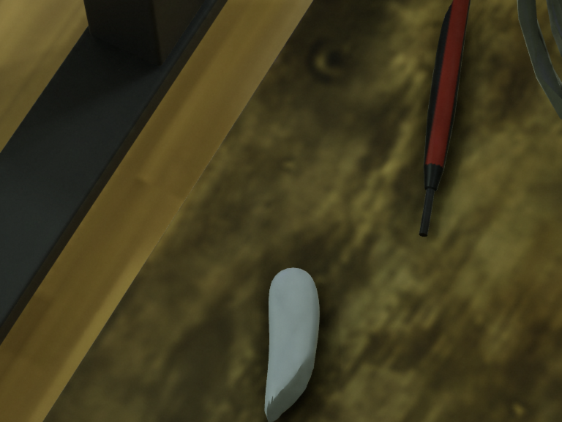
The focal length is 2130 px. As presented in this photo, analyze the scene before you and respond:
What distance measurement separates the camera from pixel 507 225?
691 mm

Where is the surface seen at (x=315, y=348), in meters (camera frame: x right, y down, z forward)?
(0.011, 0.043, 0.664)

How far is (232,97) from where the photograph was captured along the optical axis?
158.9 centimetres

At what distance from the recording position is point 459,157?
703mm

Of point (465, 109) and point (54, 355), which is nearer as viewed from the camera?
point (465, 109)

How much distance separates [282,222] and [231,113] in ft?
2.930

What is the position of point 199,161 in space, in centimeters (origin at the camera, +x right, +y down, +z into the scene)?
(-6.0, -3.6, 156.5)

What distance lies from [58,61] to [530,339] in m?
0.979

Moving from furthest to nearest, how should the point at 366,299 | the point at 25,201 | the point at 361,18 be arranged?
the point at 25,201, the point at 361,18, the point at 366,299

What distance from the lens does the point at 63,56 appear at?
161.0cm

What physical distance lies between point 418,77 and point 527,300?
8.9 centimetres

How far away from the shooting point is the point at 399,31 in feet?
2.380

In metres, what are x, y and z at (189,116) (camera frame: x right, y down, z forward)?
(-0.068, -0.070, 1.583)

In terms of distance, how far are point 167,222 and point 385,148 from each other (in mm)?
847

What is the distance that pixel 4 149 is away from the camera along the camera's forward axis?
1.493 metres

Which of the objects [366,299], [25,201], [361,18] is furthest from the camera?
[25,201]

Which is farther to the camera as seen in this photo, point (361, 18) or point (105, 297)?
point (105, 297)

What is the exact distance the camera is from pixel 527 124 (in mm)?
708

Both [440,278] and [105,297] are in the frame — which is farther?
[105,297]

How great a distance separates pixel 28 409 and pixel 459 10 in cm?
82.4

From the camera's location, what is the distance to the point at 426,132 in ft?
2.299

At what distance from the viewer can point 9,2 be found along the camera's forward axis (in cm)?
163.3

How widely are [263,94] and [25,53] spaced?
919mm
